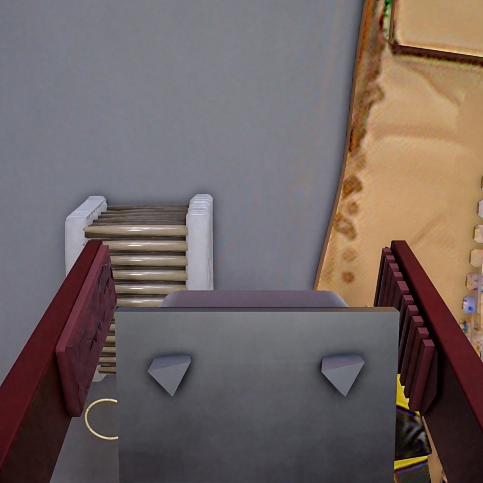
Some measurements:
Q: Which side would I find the hair comb near (476, 257) on relative to my fingers, left or right?
A: right
Q: quick check: point (355, 168) left or right of the tool tip
A: right
Q: Would a 13 centimetres advance of the TCP along its approach vector fall short of the hair comb near (476, 257)?
A: no
Q: For this frame, decide whether the end effector is aligned with point (359, 35) to within 3.3 centimetres.
A: no
